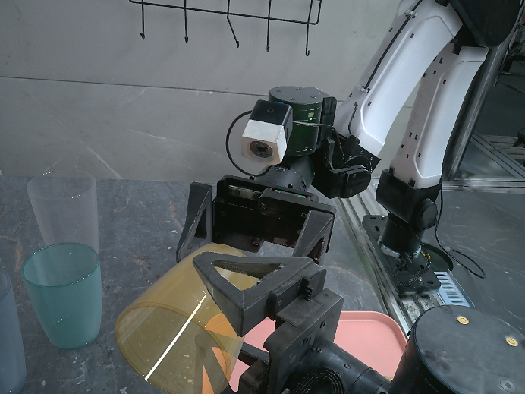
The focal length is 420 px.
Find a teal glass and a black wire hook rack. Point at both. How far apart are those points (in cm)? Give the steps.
Teal glass: at (44, 273), depth ~ 50.8 cm
Black wire hook rack: at (257, 17), depth ~ 77.6 cm
Difference across the image ~ 49.9 cm
Depth difference = 77.6 - 50.8 = 26.8 cm
Total distance = sqrt(difference across the image**2 + depth difference**2) = sqrt(49.9**2 + 26.8**2) = 56.6 cm
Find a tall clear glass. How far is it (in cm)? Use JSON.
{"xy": [54, 200], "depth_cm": 53.9}
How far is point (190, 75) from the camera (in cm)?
84.8
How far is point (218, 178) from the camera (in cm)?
97.7
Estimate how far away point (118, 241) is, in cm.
70.6
